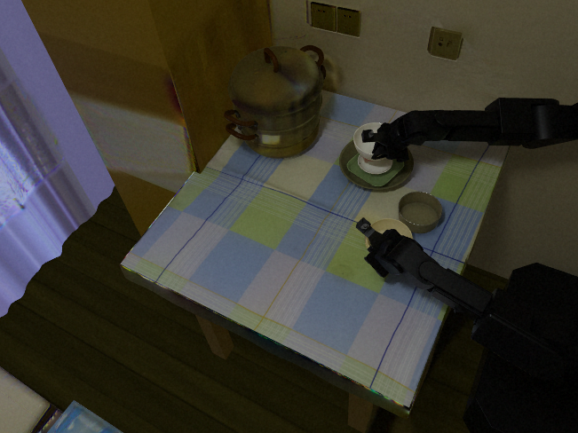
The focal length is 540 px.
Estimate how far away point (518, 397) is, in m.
1.606
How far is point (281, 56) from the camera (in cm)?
155.5
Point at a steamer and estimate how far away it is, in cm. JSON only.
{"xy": [301, 115], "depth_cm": 152.1}
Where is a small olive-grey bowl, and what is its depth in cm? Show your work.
Position in the image: (427, 209)
Endpoints: (398, 212), (442, 212)
Apparent span = 442 − 398 = 44 px
Real span ≈ 11.3 cm
Depth = focal length × real span ÷ apparent span = 540 × 11.3 ÷ 44 = 138.7 cm
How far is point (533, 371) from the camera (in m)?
1.057
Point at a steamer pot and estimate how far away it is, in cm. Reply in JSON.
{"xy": [287, 140], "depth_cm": 158.6}
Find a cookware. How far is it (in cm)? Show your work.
Position in the image: (252, 91)
Endpoints: (229, 81), (323, 81)
Apparent span = 323 − 229 = 94 px
Real span ≈ 27.1 cm
Depth = focal length × real span ÷ apparent span = 540 × 27.1 ÷ 94 = 155.7 cm
